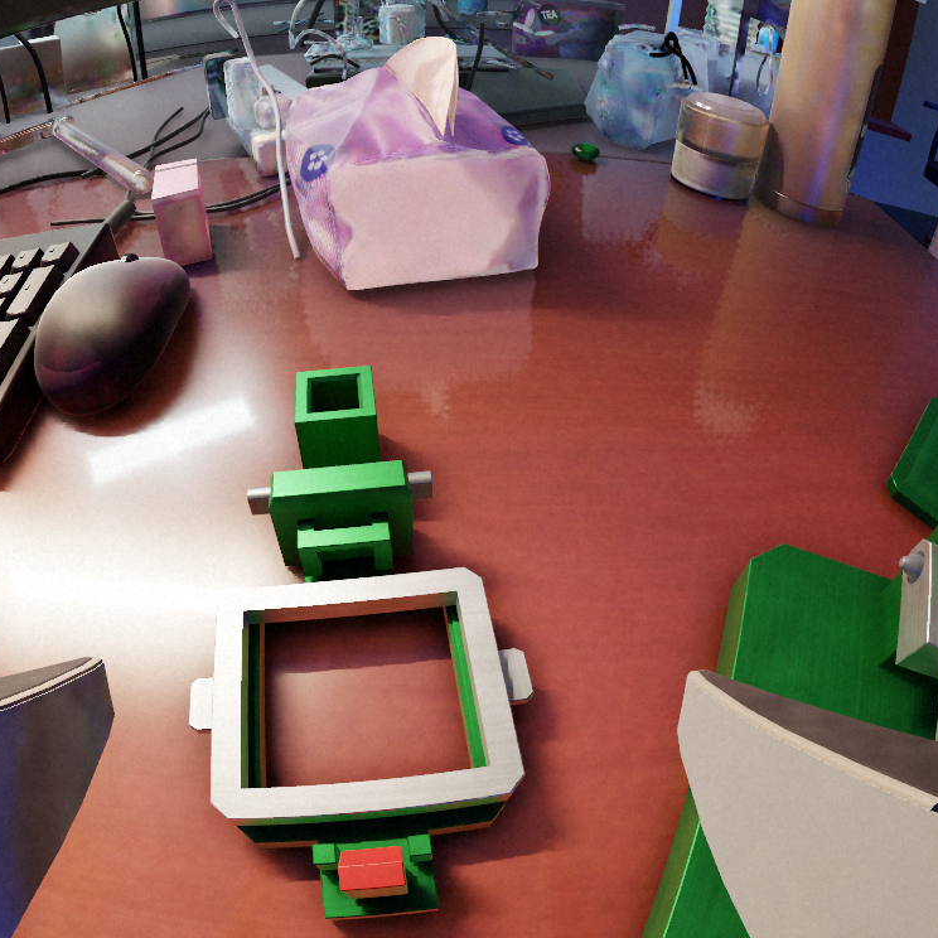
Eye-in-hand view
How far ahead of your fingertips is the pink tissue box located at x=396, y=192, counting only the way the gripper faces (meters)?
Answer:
0.186 m.
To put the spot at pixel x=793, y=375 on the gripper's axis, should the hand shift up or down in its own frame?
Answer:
Up.
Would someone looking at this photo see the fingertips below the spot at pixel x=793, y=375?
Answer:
Yes.
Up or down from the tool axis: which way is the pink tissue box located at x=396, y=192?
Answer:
Up.
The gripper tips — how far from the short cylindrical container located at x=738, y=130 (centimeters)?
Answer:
41.2 cm.
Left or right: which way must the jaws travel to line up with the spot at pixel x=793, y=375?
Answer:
Right.
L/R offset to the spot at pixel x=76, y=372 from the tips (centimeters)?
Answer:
Left: 12.4 cm.
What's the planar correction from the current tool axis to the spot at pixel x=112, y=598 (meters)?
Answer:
Left: 0.087 m, down: 0.018 m.
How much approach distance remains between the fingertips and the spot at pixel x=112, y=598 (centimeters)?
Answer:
8.1 cm.
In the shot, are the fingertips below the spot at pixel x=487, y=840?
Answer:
No.
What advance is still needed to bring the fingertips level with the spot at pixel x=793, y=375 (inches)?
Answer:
6.6 in.
